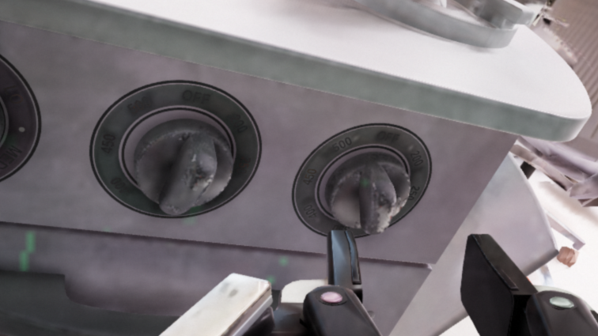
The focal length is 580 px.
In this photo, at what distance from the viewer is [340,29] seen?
8.64 inches

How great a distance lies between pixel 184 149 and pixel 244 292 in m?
0.084

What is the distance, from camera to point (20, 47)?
16.8 centimetres

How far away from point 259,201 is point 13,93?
0.094 meters

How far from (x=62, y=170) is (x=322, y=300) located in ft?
0.387

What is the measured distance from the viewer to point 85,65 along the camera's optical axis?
17.6 centimetres

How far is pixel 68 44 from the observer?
0.560ft

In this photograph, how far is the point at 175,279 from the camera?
0.239 meters

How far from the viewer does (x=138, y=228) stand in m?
0.219

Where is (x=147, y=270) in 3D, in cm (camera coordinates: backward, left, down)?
(-23.3, 6.1, 4.2)

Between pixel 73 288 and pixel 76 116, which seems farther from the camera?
pixel 73 288

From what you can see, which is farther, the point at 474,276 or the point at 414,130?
the point at 414,130

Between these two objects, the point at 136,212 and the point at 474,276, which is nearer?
the point at 474,276

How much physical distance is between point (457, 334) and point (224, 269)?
54.72 inches

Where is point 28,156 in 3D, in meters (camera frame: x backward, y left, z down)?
(-0.189, 0.089, -0.004)

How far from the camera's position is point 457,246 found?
0.419 metres

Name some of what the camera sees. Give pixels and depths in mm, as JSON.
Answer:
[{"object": "oven knob", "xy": [367, 205], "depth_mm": 215}]

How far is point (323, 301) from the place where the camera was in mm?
119
